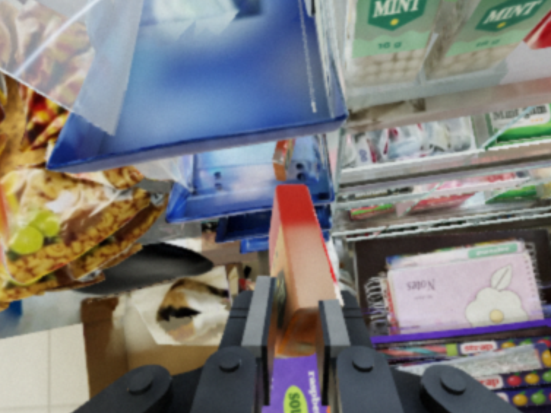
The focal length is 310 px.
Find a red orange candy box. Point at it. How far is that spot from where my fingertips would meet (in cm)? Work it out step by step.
Where the fingertips would meet: pixel (295, 310), depth ≈ 11.1 cm
Red orange candy box: pixel (304, 286), depth ≈ 10.1 cm
Ahead = object depth - fingertip depth = 10.1 - 11.1 = -1.0 cm
Right of the fingertips ≈ 0.3 cm
Down from the fingertips ≈ -1.0 cm
Distance = sqrt(ahead^2 + right^2 + down^2) = sqrt((-1.0)^2 + 0.3^2 + (-1.0)^2) = 1.4 cm
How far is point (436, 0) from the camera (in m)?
0.126
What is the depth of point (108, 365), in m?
0.950
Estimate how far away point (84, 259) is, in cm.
31.5
